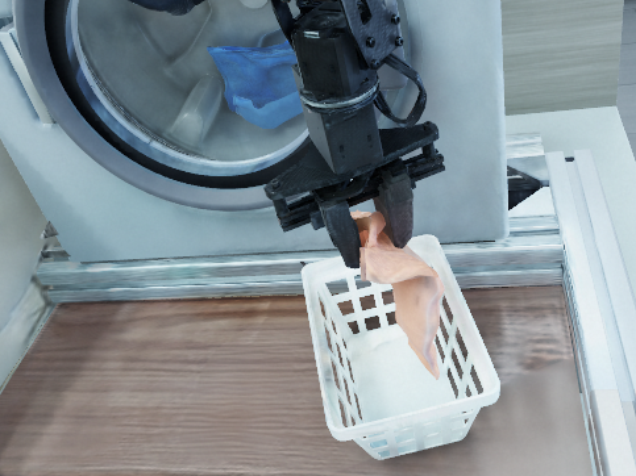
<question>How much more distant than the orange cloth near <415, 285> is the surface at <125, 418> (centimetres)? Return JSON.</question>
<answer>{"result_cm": 13.0}</answer>
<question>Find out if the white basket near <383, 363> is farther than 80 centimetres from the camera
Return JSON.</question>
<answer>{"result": false}</answer>
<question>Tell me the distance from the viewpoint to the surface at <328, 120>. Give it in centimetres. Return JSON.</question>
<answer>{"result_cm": 34.0}</answer>
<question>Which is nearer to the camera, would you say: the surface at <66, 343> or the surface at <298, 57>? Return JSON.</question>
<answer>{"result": "surface at <298, 57>"}</answer>
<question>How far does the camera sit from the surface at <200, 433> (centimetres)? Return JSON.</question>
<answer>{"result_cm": 48.6}</answer>
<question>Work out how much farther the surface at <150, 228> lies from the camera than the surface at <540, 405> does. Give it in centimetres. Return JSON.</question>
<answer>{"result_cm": 11.6}</answer>
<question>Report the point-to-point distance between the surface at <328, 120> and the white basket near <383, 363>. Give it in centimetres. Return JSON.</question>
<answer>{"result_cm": 22.0}</answer>
